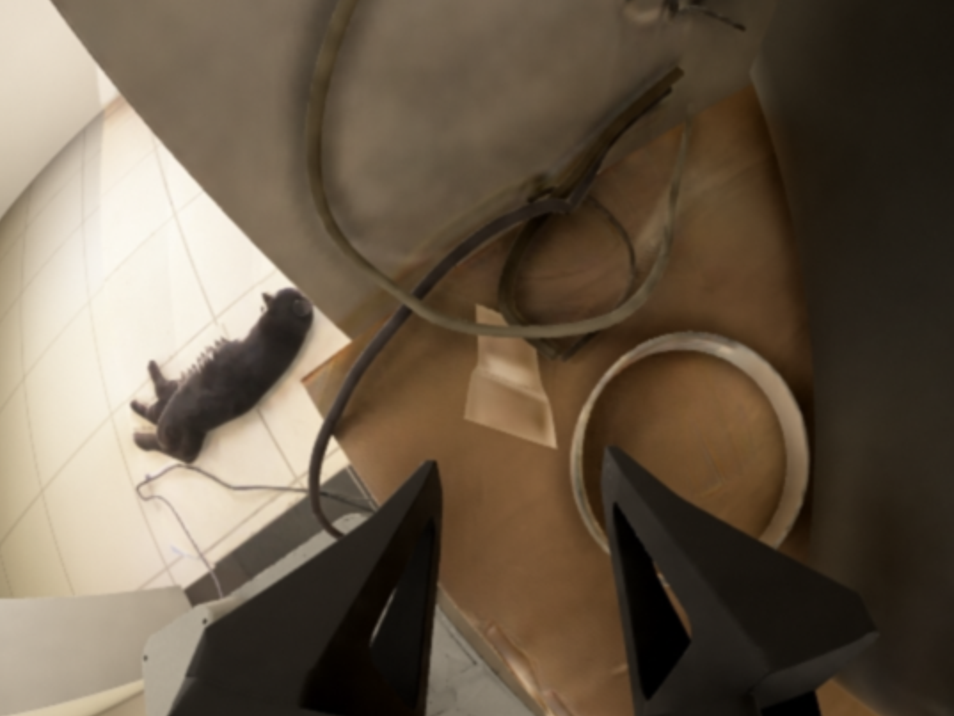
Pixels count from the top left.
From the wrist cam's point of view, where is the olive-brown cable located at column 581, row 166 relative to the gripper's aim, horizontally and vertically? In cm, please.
right by 2.7 and up by 6.9

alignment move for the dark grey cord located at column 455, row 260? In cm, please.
left by 2.1 and up by 4.0

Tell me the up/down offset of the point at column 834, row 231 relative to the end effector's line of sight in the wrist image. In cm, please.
up by 6.0

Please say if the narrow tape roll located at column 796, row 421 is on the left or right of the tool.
right

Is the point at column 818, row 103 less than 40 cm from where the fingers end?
Yep

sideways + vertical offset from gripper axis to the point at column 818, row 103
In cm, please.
right by 12.1 and up by 10.8

